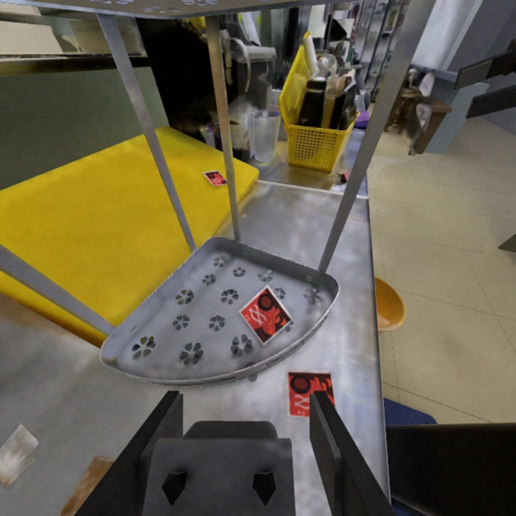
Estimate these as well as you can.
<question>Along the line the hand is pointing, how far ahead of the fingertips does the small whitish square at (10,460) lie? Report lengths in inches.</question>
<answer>3.4</answer>
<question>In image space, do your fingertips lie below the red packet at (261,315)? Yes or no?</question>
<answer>Yes</answer>
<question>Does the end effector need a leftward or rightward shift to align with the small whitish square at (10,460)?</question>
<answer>left</answer>
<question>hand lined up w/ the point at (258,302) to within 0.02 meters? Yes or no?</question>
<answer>No</answer>
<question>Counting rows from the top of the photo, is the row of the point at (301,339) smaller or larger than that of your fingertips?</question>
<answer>Smaller</answer>
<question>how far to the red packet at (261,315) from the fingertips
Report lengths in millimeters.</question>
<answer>151</answer>
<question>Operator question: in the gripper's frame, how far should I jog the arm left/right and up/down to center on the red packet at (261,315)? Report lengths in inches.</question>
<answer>right by 0.5; up by 0.6</answer>
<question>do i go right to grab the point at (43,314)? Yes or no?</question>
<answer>No</answer>
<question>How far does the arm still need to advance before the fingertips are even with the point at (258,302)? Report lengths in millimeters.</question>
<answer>163</answer>
